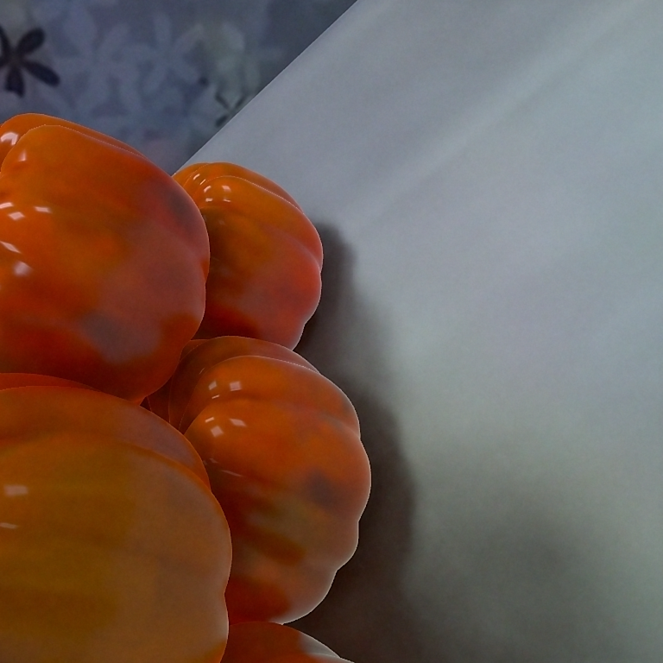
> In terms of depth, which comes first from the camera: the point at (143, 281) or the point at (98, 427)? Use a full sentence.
In this photo, of the point at (143, 281) and the point at (98, 427), the one closer to the camera is the point at (98, 427).
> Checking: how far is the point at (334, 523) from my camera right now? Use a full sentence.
The range from the camera to the point at (334, 523) is 0.157 metres.
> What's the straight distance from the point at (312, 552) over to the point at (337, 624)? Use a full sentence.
The point at (312, 552) and the point at (337, 624) are 0.038 metres apart.
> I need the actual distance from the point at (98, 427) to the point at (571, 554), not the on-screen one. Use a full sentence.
The distance from the point at (98, 427) to the point at (571, 554) is 0.110 metres.
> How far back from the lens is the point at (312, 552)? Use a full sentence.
Seen from the camera, the point at (312, 552) lies at a depth of 0.152 metres.
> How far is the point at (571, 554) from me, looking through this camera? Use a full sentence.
From where the picture was taken, the point at (571, 554) is about 0.147 metres away.
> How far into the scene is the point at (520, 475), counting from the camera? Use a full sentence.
The range from the camera to the point at (520, 475) is 0.163 metres.
